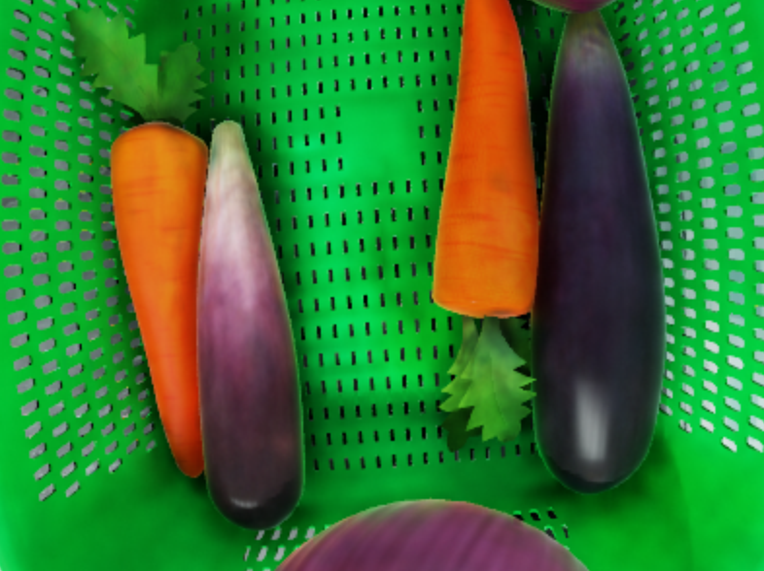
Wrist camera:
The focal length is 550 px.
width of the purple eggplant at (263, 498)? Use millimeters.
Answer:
35 millimeters.
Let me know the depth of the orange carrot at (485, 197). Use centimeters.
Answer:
18.0 centimeters.
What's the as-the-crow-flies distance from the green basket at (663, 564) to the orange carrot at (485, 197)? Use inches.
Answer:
5.7 inches.
